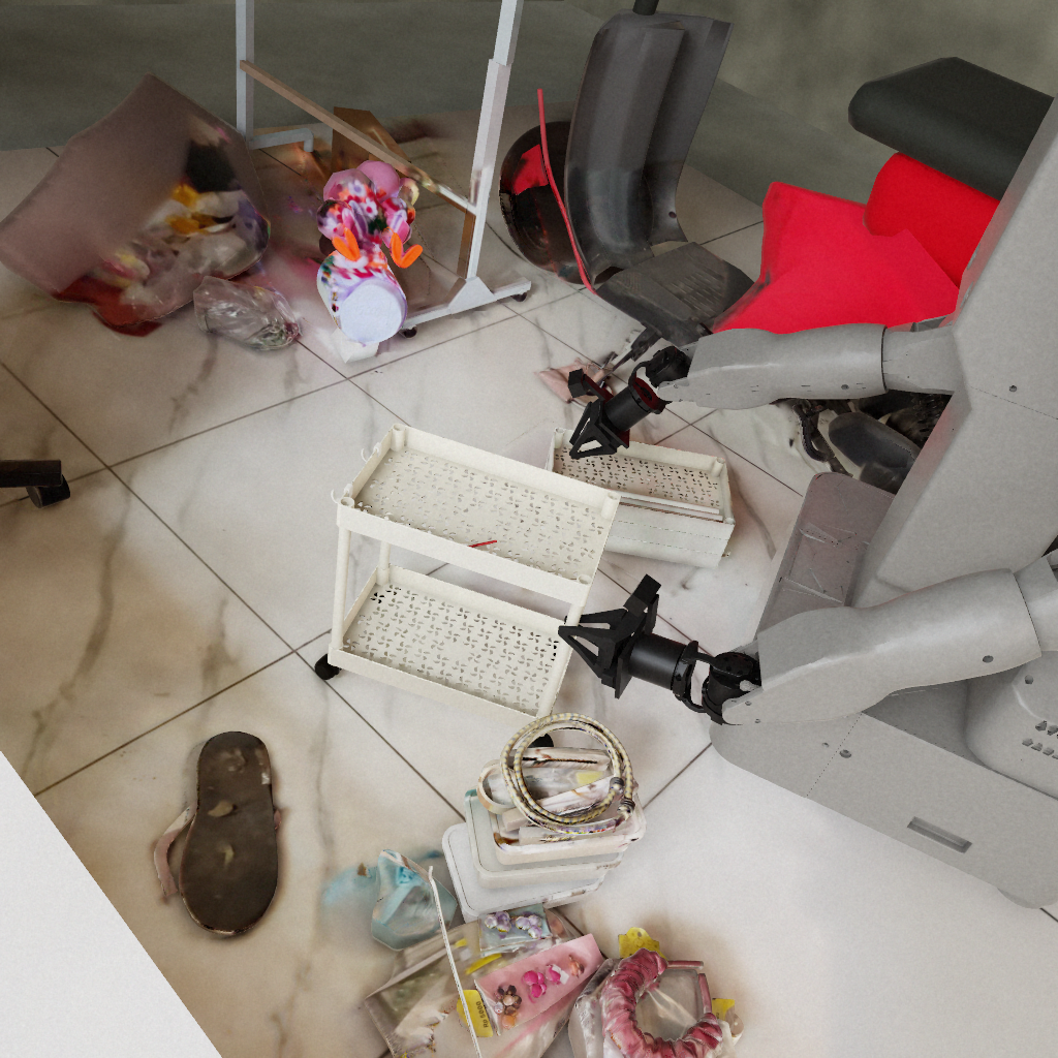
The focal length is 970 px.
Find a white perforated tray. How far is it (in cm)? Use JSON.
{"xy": [456, 552], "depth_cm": 115.4}
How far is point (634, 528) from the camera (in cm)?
165.3
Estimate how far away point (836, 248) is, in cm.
163.4
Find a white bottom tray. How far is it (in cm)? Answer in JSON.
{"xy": [364, 663], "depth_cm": 132.9}
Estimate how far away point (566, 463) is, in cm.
173.5
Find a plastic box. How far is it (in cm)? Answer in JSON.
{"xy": [480, 835], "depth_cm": 112.2}
